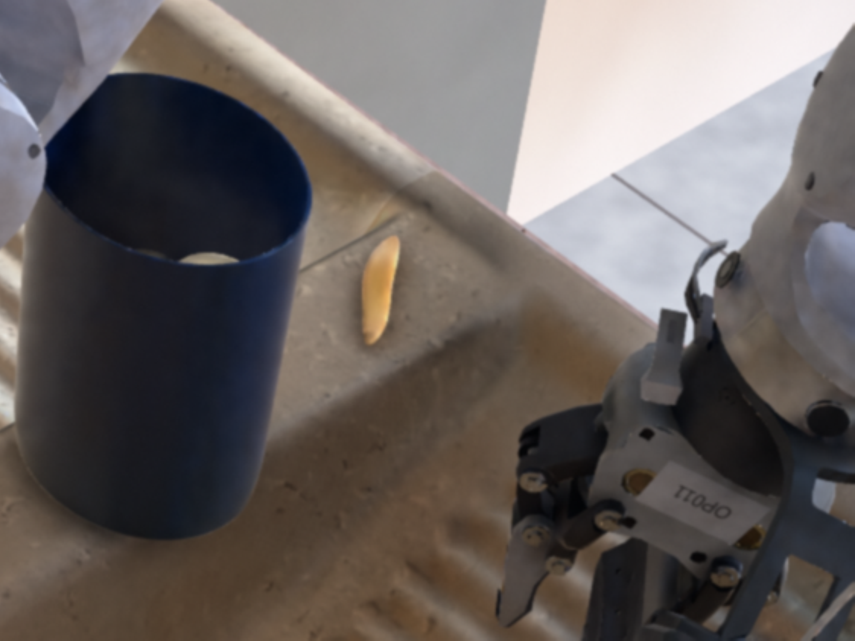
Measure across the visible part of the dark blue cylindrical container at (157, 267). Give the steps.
Physical size ≈ 16.9 cm
Endpoints: (107, 529), (193, 82)
Apparent size = √((193 − 107)² + (529 − 82)²) = 455 px
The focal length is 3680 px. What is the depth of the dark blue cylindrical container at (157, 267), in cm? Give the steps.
Depth = focal length × physical size / apparent size = 3680 × 16.9 / 455 = 136.7 cm
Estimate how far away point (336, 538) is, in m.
1.469
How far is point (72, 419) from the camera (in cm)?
134.6
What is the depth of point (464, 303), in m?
1.497
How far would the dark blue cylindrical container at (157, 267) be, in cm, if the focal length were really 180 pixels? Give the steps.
Depth = focal length × physical size / apparent size = 180 × 16.9 / 455 = 6.7 cm
